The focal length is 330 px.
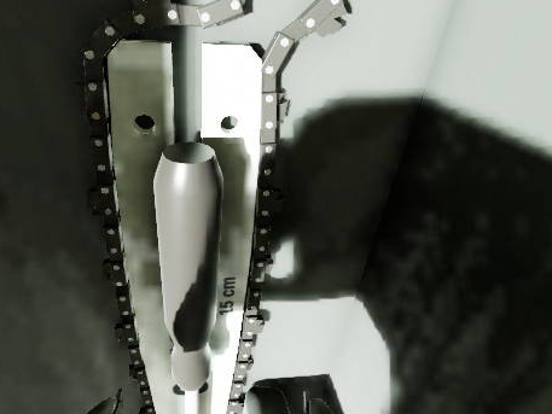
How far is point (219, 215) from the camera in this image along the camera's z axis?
0.253 feet

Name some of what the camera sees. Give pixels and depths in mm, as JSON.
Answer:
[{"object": "screwdriver", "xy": [181, 219], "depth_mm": 71}, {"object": "saw chain", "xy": [312, 19], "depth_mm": 68}]

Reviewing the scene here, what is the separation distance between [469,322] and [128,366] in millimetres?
112

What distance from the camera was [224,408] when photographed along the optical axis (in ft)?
0.488

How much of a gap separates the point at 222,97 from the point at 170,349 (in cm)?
9.2

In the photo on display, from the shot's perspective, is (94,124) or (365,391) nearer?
(94,124)

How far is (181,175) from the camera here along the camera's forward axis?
0.066 metres

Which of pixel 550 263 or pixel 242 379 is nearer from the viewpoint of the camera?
pixel 550 263

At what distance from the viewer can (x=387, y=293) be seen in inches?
4.39

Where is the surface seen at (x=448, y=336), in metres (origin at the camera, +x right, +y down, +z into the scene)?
(0.039, 0.029, 0.088)

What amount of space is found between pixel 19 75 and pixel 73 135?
1.6 centimetres

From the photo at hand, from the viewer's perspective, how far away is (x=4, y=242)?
0.084 metres

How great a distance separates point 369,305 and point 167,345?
0.071m

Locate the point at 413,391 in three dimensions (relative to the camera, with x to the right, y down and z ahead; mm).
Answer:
(35, 49, 102)

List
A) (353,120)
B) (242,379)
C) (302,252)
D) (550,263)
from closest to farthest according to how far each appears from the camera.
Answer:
(550,263)
(353,120)
(302,252)
(242,379)

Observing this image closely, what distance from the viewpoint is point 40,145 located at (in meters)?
0.072

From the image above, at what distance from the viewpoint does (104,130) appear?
71mm

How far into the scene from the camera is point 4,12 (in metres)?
0.056
